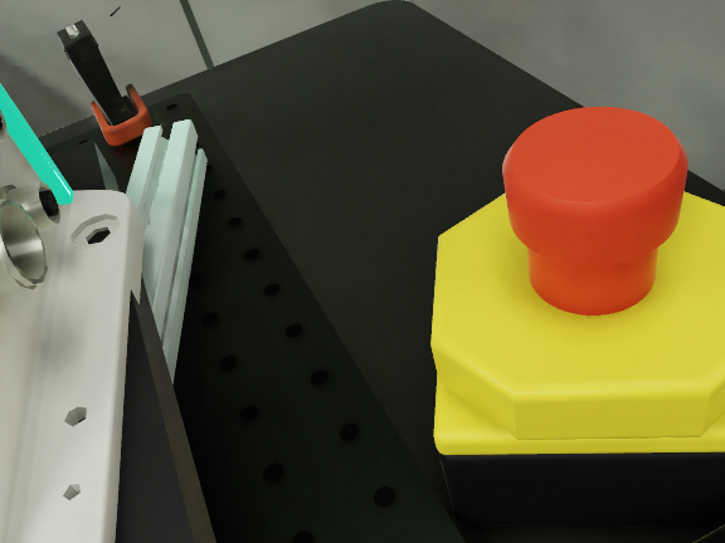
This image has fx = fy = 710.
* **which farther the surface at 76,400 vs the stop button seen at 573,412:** surface at 76,400
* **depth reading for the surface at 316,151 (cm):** 35.5
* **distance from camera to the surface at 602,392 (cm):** 14.8
